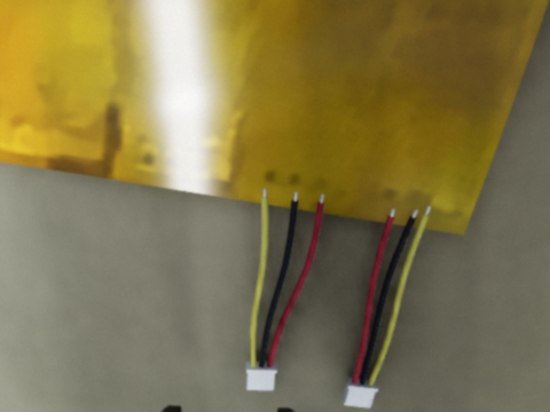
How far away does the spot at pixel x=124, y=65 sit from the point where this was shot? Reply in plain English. In this image, the depth of the spot at pixel x=124, y=65 is roughly 0.098 m.
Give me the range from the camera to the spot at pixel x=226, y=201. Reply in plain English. The camera sees the spot at pixel x=226, y=201 at a depth of 0.111 m.
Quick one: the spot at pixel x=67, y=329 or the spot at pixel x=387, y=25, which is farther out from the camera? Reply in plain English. Comparing how far the spot at pixel x=387, y=25 and the spot at pixel x=67, y=329 are from the camera, the farther is the spot at pixel x=67, y=329.
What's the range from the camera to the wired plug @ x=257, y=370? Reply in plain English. The wired plug @ x=257, y=370 appears at a camera distance of 0.121 m.
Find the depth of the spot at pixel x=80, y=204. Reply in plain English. The depth of the spot at pixel x=80, y=204 is 0.109 m.
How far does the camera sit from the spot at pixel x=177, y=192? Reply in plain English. From where the picture was taken, the spot at pixel x=177, y=192 is about 0.109 m away.
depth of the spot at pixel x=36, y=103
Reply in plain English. Seen from the camera, the spot at pixel x=36, y=103 lies at a depth of 0.099 m.
